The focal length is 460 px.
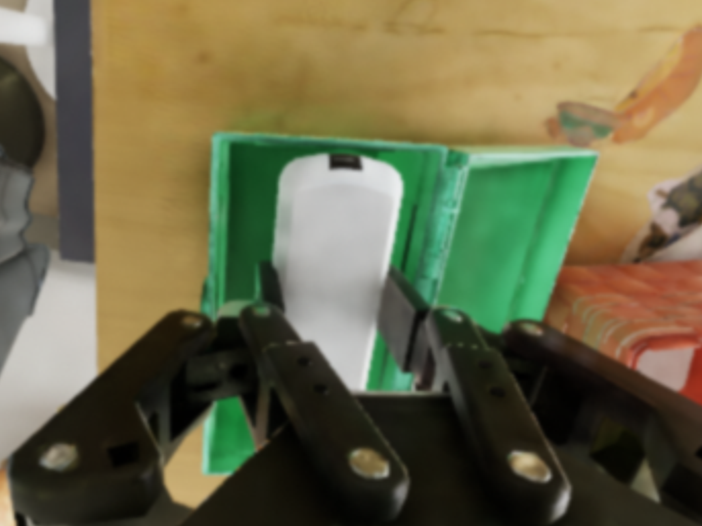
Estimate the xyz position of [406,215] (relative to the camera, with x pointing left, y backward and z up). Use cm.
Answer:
(-1.7, -17.9, 1.8)

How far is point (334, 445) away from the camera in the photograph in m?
0.073

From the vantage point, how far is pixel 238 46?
0.601 ft

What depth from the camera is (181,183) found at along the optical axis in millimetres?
196

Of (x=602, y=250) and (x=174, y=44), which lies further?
(x=602, y=250)

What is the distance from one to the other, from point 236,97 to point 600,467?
6.74 inches

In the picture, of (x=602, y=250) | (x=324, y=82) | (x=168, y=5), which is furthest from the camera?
(x=602, y=250)

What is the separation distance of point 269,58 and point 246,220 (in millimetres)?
68

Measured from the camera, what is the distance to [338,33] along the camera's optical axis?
0.192m

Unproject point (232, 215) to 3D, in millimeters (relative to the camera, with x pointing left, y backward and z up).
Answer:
(57, -205, 22)

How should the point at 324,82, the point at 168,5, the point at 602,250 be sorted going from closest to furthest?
the point at 168,5, the point at 324,82, the point at 602,250

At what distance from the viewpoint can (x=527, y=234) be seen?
0.740 feet

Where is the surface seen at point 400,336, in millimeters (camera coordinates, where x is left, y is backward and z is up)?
(-12, -148, -22)

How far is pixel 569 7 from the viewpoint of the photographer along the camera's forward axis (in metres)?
0.213

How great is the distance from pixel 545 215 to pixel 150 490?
199mm

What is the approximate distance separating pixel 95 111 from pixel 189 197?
53 mm

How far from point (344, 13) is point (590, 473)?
0.175 m

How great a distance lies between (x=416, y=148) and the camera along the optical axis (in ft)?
0.510

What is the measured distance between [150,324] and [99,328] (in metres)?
0.026

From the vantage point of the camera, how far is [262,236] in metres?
0.212

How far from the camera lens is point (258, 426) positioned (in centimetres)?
10.5
